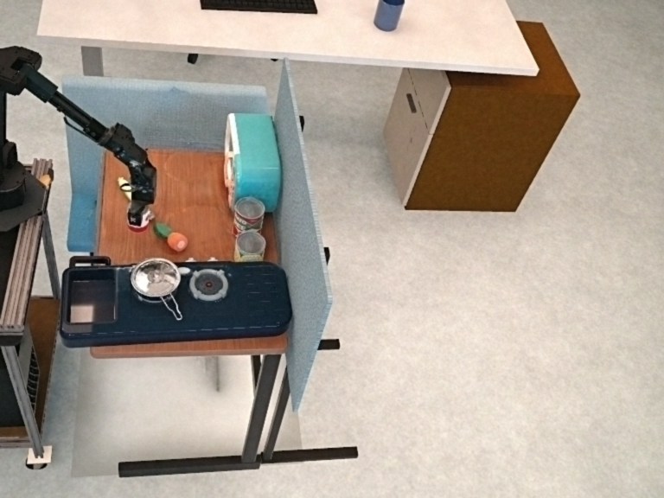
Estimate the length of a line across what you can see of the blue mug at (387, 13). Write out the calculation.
Real size: about 7.7 cm
Edge pixels: (376, 11), (400, 17)
Size in pixels = sqrt((400 - 376)^2 + (17 - 11)^2) = 25 px
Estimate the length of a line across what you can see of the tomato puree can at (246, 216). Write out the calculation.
Real size: about 6.4 cm
Edge pixels: (234, 216), (262, 218)
Size in pixels = sqrt((262 - 234)^2 + (218 - 216)^2) = 28 px
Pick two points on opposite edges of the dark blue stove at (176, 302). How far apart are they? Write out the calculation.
Real size: about 46.8 cm
Edge pixels: (60, 302), (291, 302)
Size in pixels = 291 - 60 = 231 px
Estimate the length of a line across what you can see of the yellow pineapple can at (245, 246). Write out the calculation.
Real size: about 6.8 cm
Edge pixels: (235, 246), (265, 246)
Size in pixels = 265 - 235 = 30 px
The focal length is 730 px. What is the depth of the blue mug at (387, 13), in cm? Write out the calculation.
Distance from the camera = focal length * real size / size in pixels = 730 * 7.7 / 25 = 224.8 cm
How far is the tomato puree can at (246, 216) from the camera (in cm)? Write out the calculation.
Distance from the camera = focal length * real size / size in pixels = 730 * 6.4 / 28 = 166.9 cm
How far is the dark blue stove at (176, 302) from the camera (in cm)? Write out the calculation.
Distance from the camera = focal length * real size / size in pixels = 730 * 46.8 / 231 = 147.9 cm
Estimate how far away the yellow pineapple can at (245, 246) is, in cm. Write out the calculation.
Distance from the camera = focal length * real size / size in pixels = 730 * 6.8 / 30 = 165.5 cm
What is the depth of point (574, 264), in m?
2.819
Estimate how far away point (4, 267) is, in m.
1.556
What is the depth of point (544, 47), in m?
2.633
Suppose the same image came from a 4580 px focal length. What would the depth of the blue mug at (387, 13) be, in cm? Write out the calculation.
Distance from the camera = focal length * real size / size in pixels = 4580 * 7.7 / 25 = 1410.6 cm
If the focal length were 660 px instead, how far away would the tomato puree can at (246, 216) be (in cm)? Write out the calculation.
Distance from the camera = focal length * real size / size in pixels = 660 * 6.4 / 28 = 150.9 cm
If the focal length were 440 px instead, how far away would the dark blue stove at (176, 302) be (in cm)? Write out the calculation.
Distance from the camera = focal length * real size / size in pixels = 440 * 46.8 / 231 = 89.1 cm
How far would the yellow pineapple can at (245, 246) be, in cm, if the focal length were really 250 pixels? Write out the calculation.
Distance from the camera = focal length * real size / size in pixels = 250 * 6.8 / 30 = 56.7 cm
